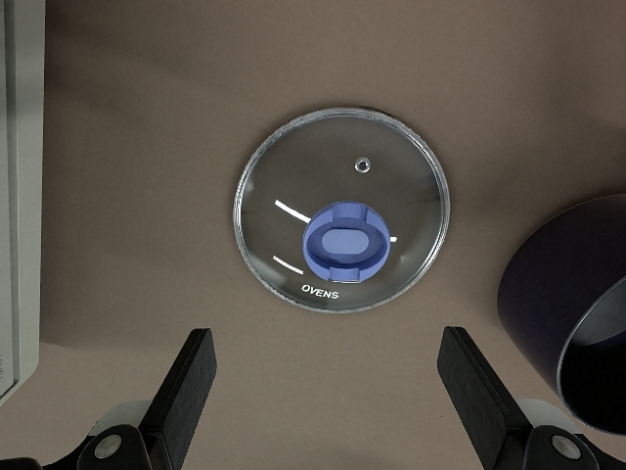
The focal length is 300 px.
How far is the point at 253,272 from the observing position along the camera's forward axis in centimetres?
25.2

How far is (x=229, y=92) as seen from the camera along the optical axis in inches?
8.14

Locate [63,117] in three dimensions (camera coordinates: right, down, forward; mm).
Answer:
(-179, -84, 213)

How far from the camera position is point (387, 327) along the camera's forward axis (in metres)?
0.285

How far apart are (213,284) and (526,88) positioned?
28.6 centimetres

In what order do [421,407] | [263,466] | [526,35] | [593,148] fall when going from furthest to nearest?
[263,466]
[421,407]
[593,148]
[526,35]

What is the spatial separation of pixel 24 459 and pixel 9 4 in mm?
212

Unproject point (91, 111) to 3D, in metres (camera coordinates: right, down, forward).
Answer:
(-0.158, -0.088, 0.211)

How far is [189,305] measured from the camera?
0.275 metres

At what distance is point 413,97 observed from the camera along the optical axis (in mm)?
208

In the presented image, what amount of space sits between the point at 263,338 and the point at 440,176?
0.215 meters

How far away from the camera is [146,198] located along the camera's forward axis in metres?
0.236

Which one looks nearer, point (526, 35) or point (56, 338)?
point (526, 35)

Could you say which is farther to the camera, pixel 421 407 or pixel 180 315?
pixel 421 407

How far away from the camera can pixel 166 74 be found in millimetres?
202

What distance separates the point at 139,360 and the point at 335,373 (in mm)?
201

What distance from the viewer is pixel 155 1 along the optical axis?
0.187m

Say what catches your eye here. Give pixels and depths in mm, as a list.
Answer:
- glass pot lid [341, 238]: 205 mm
